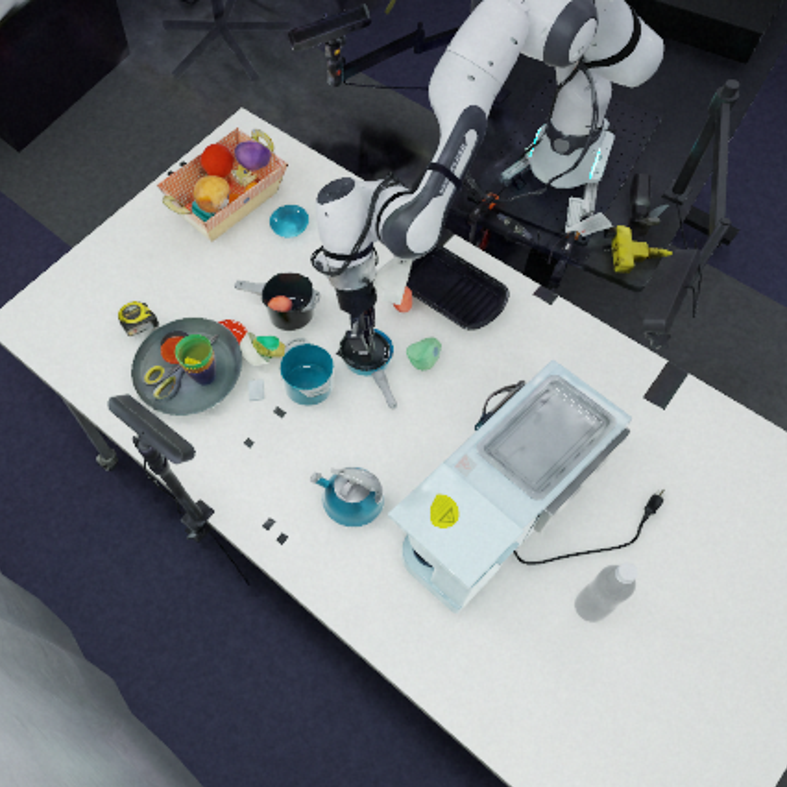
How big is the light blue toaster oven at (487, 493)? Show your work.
True span: about 48.0 cm
Edges: (412, 576), (588, 384)
Span in the image = sqrt((588 - 412)^2 + (576 - 384)^2) = 260 px
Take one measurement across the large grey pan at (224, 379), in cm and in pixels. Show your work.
True span: about 24.8 cm
Edges: (131, 366), (241, 366)
Span in the image = 241 - 131 = 110 px
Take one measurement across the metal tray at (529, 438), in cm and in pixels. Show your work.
True span: about 14.9 cm
Edges: (517, 405), (577, 465)
Span in the image = sqrt((577 - 517)^2 + (465 - 405)^2) = 85 px
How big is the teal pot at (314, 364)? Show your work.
True span: about 13.6 cm
Edges: (303, 404), (309, 341)
Span in the image = sqrt((309 - 303)^2 + (404 - 341)^2) = 63 px
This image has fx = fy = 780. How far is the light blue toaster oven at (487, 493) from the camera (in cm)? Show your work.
Depth = focal length * true span / span in the image = 780 * 48.0 / 260 = 144.0 cm
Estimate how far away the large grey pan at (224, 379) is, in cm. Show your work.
Depth = focal length * true span / span in the image = 780 * 24.8 / 110 = 175.9 cm
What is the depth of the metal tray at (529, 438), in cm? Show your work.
Depth = focal length * true span / span in the image = 780 * 14.9 / 85 = 136.7 cm
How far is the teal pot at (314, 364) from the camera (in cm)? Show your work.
Depth = focal length * true span / span in the image = 780 * 13.6 / 63 = 168.4 cm
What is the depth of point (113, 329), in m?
1.829
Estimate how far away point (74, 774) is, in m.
1.107
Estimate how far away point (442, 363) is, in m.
1.723
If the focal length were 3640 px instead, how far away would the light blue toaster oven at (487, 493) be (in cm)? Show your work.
Depth = focal length * true span / span in the image = 3640 * 48.0 / 260 = 672.0 cm
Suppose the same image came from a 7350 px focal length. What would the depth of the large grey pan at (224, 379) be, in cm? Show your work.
Depth = focal length * true span / span in the image = 7350 * 24.8 / 110 = 1657.1 cm
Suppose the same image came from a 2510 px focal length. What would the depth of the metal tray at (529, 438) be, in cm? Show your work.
Depth = focal length * true span / span in the image = 2510 * 14.9 / 85 = 440.0 cm
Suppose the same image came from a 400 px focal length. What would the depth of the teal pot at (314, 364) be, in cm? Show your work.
Depth = focal length * true span / span in the image = 400 * 13.6 / 63 = 86.3 cm
